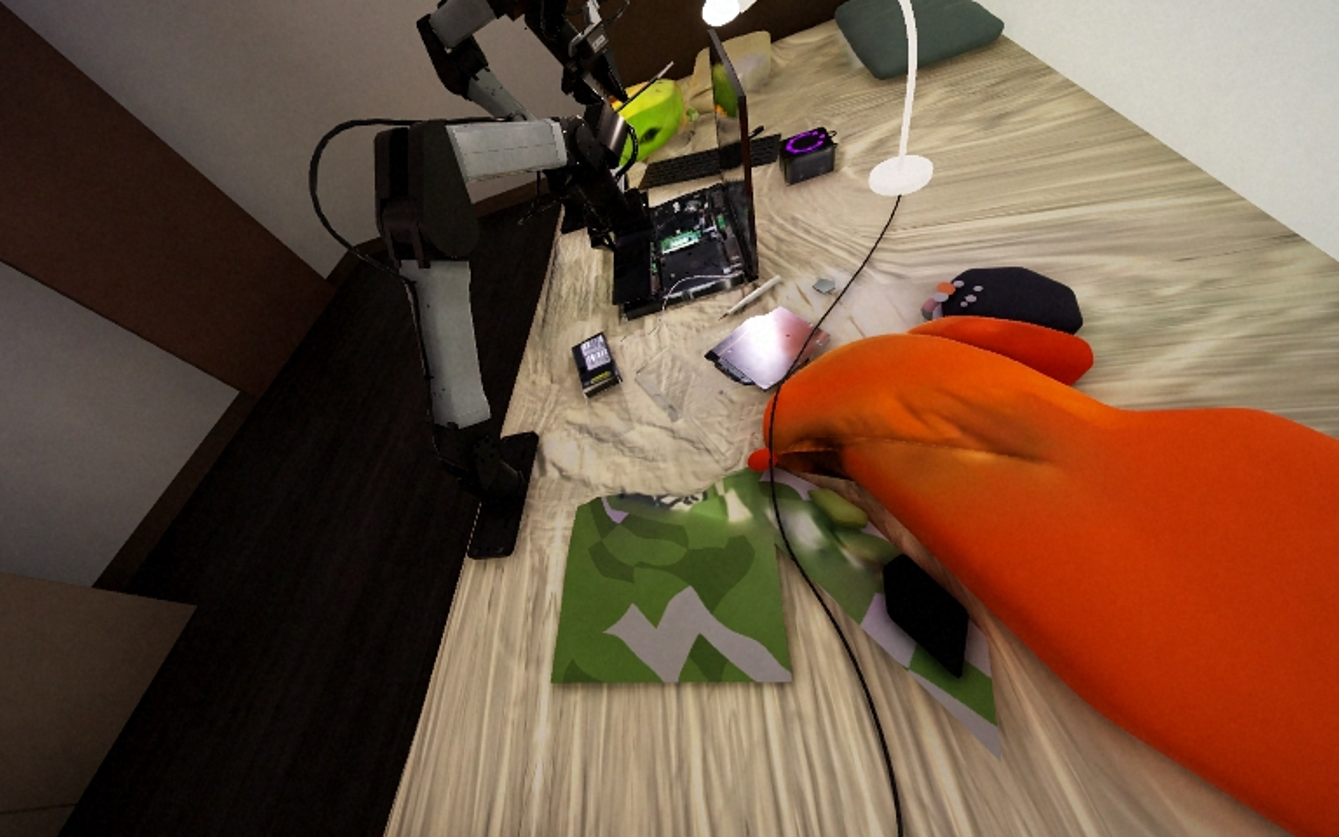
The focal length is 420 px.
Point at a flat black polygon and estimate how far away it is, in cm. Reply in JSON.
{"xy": [945, 639], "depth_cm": 36.2}
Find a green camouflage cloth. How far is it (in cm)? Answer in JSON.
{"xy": [689, 586], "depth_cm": 47.6}
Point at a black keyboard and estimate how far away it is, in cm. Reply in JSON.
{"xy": [652, 173], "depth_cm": 107.2}
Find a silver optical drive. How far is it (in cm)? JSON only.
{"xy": [780, 344], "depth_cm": 62.8}
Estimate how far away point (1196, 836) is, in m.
0.284
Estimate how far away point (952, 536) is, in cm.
35.5
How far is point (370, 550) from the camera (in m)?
1.318
